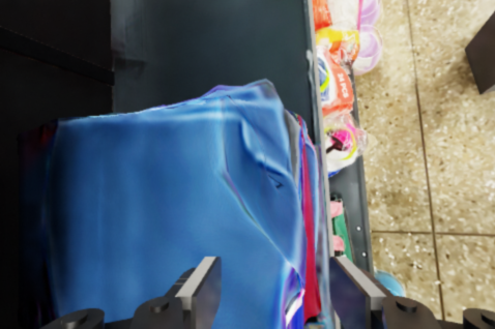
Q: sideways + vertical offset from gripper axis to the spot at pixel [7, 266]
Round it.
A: 0.36 meters left, 0.08 meters down.
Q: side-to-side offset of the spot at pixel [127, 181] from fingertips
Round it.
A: 0.12 meters left.
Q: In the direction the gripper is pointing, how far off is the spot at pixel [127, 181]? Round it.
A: 0.08 meters.
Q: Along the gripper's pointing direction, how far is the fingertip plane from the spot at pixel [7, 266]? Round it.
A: 0.21 meters.
